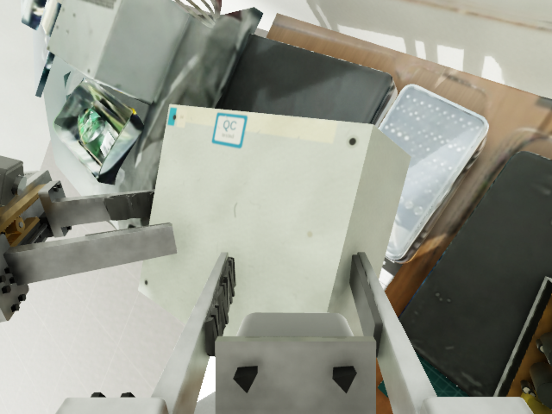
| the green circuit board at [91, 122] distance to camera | 0.517 metres |
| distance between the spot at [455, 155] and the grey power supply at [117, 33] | 0.410 metres |
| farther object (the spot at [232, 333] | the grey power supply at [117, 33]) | the grey power supply at [117, 33] |
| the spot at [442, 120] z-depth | 0.294 metres |
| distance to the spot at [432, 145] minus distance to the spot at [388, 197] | 0.113 metres |
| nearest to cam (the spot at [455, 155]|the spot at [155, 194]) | the spot at [155, 194] |
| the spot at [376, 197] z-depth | 0.163 metres |
